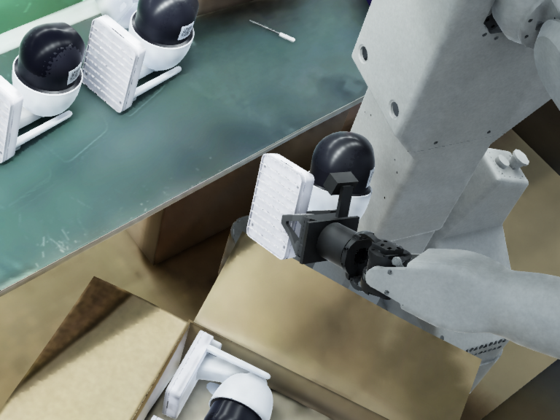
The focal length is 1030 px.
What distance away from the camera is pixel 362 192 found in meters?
1.662

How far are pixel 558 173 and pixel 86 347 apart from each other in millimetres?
1647

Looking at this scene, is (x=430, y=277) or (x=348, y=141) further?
(x=348, y=141)

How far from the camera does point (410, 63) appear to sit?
1.546m

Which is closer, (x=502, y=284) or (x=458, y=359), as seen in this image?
(x=502, y=284)

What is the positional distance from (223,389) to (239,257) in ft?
0.884

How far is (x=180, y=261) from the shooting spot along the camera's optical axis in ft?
8.345

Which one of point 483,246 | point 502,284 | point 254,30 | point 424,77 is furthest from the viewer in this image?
point 483,246

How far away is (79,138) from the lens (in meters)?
1.751

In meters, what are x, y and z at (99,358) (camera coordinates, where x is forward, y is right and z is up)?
(1.838, -0.321, -0.264)

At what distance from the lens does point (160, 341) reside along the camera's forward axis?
6.190ft

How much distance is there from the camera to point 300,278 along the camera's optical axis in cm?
200.7

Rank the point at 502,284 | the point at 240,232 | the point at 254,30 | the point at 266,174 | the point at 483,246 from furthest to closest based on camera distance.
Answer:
the point at 240,232 > the point at 483,246 > the point at 254,30 > the point at 266,174 > the point at 502,284

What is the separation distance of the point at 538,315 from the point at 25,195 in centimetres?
83.2

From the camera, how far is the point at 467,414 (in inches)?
96.86

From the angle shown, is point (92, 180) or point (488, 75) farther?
point (92, 180)

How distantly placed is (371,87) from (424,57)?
0.181m

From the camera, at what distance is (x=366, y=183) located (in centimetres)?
166.1

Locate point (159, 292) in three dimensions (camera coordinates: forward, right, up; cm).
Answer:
(248.2, -29.0, -19.7)

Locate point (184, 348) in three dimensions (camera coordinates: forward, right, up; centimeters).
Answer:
(201.2, -18.7, -26.9)

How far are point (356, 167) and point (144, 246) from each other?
3.289 feet

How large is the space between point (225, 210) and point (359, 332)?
66.9 cm

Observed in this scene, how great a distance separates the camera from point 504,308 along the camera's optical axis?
4.395 feet
